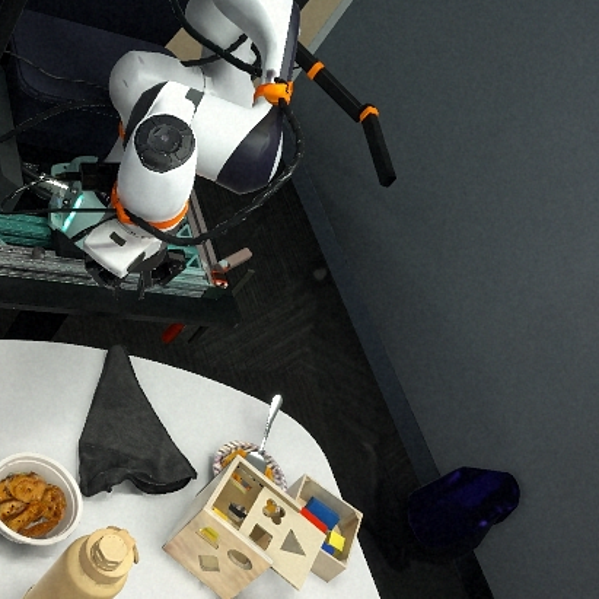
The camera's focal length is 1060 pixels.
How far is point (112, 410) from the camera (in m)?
1.82
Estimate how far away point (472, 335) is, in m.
3.15
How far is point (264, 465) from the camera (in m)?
1.90
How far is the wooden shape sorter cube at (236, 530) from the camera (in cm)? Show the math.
Real span ≈ 22.6 cm
Edges: (195, 497), (303, 585)
Span in the image = sqrt((303 - 195)^2 + (585 - 497)^2) = 139 px
Distance = focal length * real span / span in the image = 1060 * 22.6 / 139 = 172.3 cm
